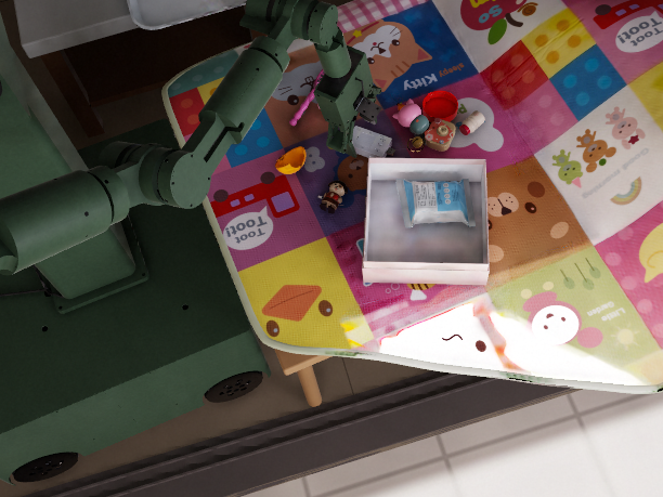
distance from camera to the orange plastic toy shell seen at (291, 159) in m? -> 1.42
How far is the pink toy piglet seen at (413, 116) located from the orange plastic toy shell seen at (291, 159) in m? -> 0.23
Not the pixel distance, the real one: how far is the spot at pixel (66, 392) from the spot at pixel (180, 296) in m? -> 0.26
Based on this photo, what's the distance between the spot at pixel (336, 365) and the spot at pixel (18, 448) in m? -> 0.66
